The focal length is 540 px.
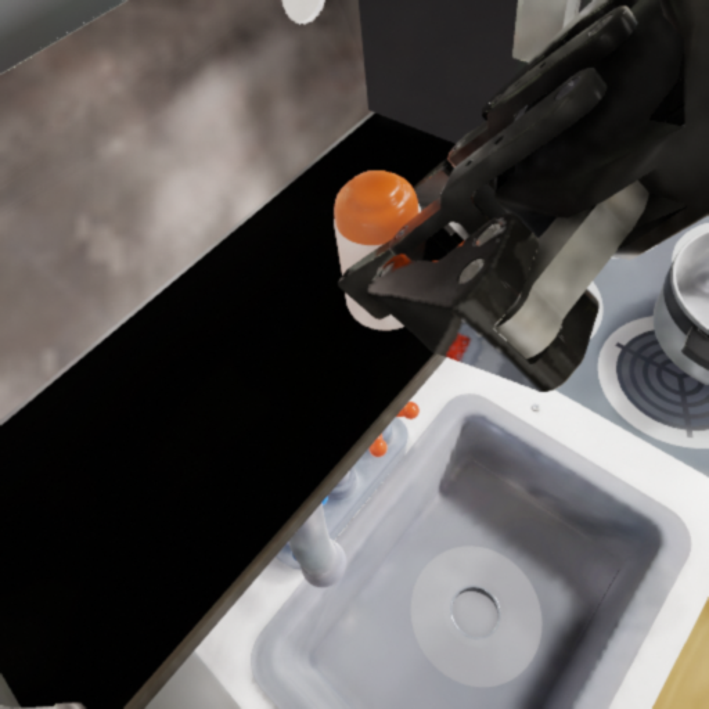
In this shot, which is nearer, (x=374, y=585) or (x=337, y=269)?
(x=337, y=269)

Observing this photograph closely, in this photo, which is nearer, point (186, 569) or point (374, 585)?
point (186, 569)

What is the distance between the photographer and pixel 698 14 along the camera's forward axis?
7.5cm

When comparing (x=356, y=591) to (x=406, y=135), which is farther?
(x=356, y=591)

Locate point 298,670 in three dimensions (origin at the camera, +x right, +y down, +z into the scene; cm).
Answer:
(-3.8, 21.4, 36.4)

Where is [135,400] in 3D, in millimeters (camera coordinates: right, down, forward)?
(-89, 19, 218)

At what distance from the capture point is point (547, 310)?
96 millimetres

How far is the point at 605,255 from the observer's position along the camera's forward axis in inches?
3.87

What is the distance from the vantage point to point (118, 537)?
188 millimetres

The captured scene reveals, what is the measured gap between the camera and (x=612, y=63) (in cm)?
12.0

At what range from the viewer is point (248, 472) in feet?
0.64

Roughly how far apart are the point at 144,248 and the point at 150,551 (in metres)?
0.13

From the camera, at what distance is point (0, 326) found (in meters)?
0.20

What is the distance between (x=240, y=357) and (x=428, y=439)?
0.22 meters

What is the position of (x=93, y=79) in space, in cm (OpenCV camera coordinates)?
(-9.0, -9.5, 18.6)

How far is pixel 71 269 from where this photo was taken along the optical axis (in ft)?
0.70

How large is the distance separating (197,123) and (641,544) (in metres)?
0.38

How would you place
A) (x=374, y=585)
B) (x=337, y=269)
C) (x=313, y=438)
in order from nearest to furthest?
(x=313, y=438)
(x=337, y=269)
(x=374, y=585)

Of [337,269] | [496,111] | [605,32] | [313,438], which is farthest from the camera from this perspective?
[337,269]

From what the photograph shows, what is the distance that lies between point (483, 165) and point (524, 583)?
1.235 feet

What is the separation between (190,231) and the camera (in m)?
0.25

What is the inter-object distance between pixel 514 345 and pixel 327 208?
0.19 metres

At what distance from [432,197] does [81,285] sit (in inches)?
5.75
